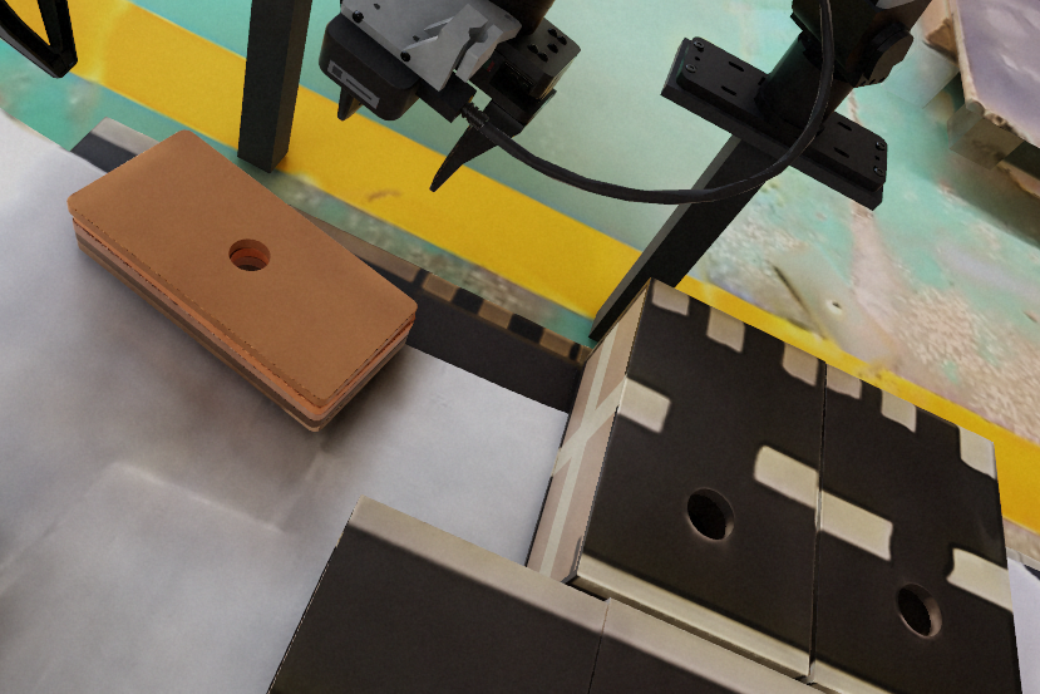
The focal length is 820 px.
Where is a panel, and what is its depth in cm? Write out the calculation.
Location: (310, 275)
Opposite edges: (122, 164), (372, 358)
Apparent size = sqrt((372 - 122)**2 + (358 - 164)**2) = 316 px
True size ~ 20.6 cm
Distance from the camera = focal length * true size / apparent size = 820 * 20.6 / 316 = 53.5 cm
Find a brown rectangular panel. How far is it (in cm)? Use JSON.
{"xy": [221, 344], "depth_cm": 50.7}
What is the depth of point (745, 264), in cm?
114.8
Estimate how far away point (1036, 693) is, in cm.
60.3
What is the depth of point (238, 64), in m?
1.03
